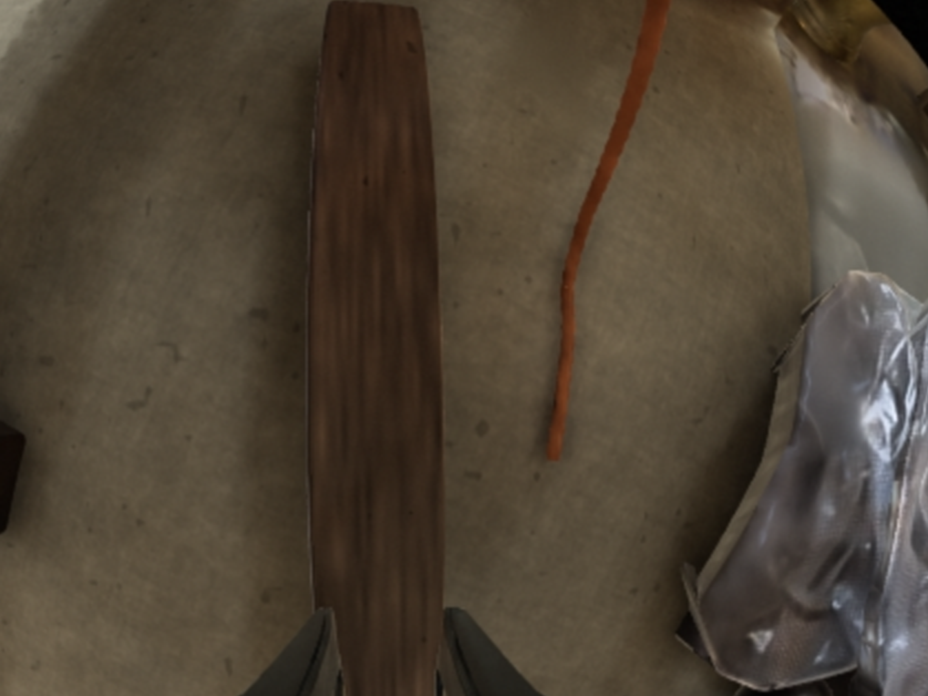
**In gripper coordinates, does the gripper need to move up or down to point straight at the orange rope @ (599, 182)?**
up

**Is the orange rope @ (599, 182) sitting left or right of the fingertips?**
right

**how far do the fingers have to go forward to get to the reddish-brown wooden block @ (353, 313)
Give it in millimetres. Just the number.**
73

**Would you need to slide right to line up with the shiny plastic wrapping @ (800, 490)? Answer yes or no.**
yes

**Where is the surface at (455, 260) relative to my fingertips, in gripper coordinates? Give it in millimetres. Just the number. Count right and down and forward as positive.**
28, -62, 128

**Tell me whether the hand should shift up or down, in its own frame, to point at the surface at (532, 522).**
down

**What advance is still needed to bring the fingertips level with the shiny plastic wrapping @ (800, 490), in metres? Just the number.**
0.054

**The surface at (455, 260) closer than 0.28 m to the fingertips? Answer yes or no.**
yes

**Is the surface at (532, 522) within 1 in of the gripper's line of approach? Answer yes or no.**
no

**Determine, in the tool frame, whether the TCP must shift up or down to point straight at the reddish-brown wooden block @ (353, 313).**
up

